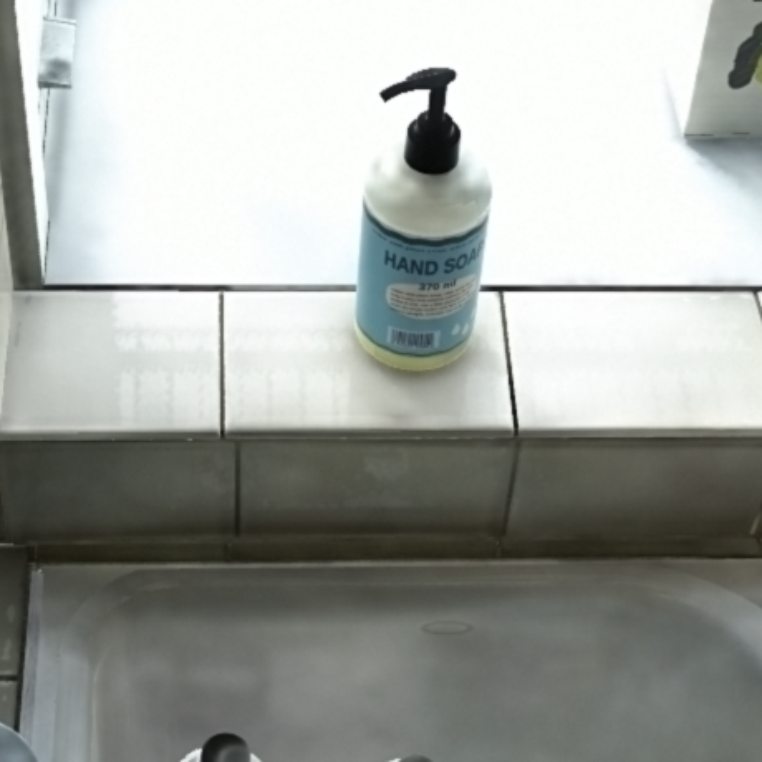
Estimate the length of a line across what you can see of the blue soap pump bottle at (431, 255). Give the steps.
Actual size ~ 6.6 cm
Opposite edges: (359, 249), (483, 260)
Size in the image = sqrt((483 - 359)**2 + (260 - 249)**2) = 124 px
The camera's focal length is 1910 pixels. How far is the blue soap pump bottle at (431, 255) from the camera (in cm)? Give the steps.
Depth = focal length * actual size / size in the image = 1910 * 6.6 / 124 = 101.7 cm
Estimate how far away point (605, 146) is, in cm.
119.5
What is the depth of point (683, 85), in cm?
119.7
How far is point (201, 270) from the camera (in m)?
1.103
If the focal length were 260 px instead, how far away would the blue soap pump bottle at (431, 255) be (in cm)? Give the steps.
Depth = focal length * actual size / size in the image = 260 * 6.6 / 124 = 13.8 cm
